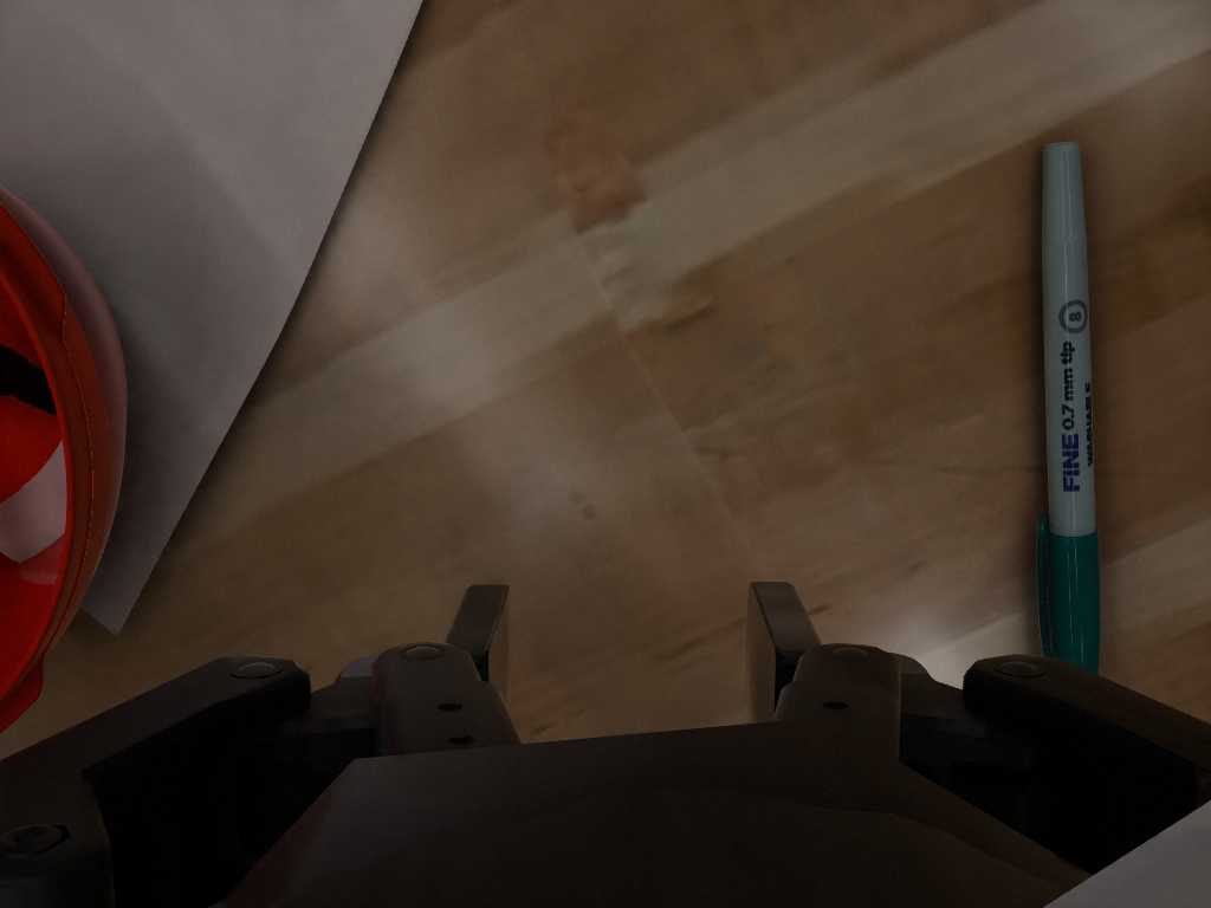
Question: Can you estimate how long the green capped marker at (1057, 274) is?
Answer: 92 millimeters

Question: Measure the width of the green capped marker at (1057, 274) from the image.
Answer: 10 millimeters

